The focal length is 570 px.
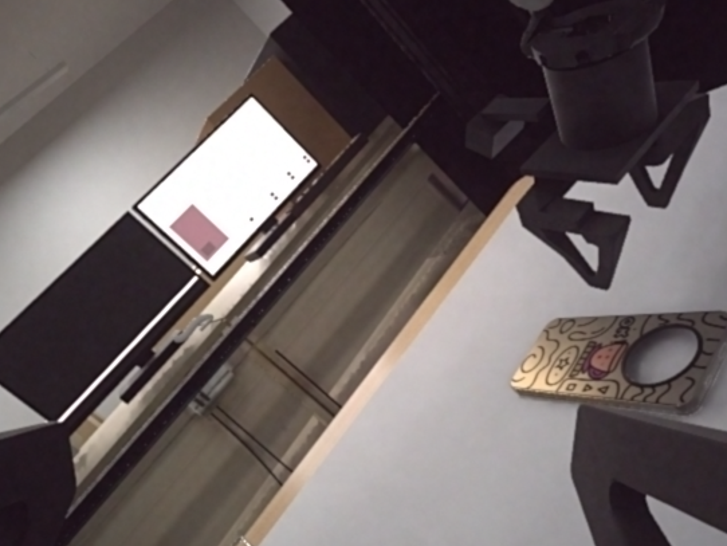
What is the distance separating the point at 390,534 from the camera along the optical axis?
1.547 ft

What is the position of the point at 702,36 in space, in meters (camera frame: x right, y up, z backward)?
(0.794, 0.553, -1.367)

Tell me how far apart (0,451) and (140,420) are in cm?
168.9

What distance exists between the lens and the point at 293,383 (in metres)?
1.838

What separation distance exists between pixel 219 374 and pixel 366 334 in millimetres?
544

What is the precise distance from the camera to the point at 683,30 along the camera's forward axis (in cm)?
137.7

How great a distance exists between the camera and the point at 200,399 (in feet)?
5.439

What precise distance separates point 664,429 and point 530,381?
413mm

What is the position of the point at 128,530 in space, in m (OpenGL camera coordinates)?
(-0.659, -0.721, -1.569)

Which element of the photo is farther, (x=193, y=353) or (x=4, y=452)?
(x=193, y=353)

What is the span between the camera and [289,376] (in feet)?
6.036

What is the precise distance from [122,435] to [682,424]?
1.730m

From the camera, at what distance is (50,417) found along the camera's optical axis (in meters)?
1.657

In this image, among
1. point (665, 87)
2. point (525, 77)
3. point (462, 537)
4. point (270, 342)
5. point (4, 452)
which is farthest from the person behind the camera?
point (270, 342)

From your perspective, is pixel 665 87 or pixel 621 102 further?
pixel 665 87

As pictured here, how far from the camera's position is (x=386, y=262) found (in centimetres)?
207.5

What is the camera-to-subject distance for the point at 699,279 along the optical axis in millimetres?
429

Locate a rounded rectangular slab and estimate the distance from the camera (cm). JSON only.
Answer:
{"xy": [574, 357], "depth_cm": 45.0}
